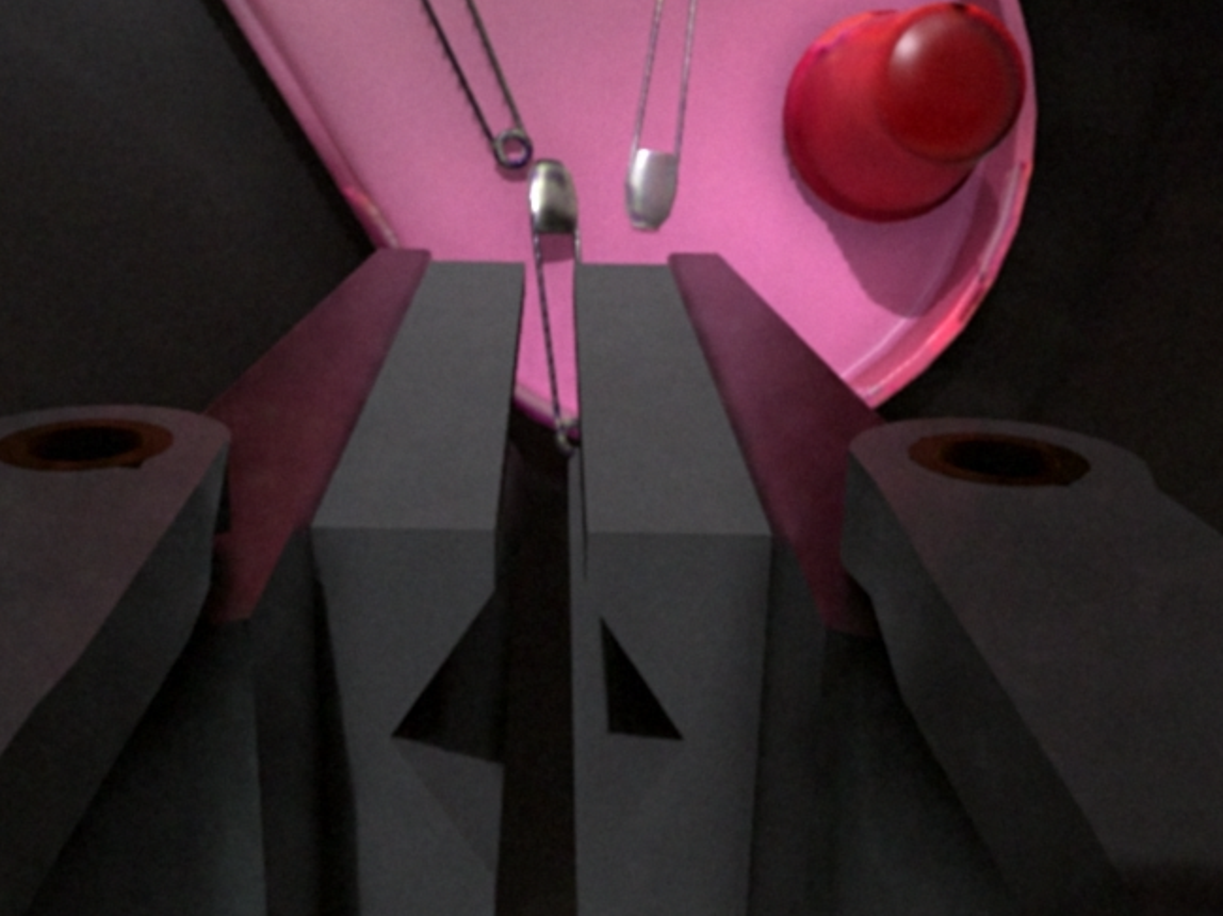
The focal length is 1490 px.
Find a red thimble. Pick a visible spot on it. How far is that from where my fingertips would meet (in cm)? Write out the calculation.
Where the fingertips would meet: at (547, 385), depth: about 11.9 cm
Red thimble: at (892, 87), depth: about 12.9 cm
Forward = object depth - fingertip depth = 12.9 - 11.9 = 1.0 cm
Right of the fingertips: about 3.0 cm
Down from the fingertips: about -2.6 cm
Straight-line distance = sqrt(forward^2 + right^2 + down^2) = sqrt(1.0^2 + 3.0^2 + (-2.6)^2) = 4.1 cm
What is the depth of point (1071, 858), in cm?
3.0
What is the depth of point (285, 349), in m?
0.086
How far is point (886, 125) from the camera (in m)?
0.130
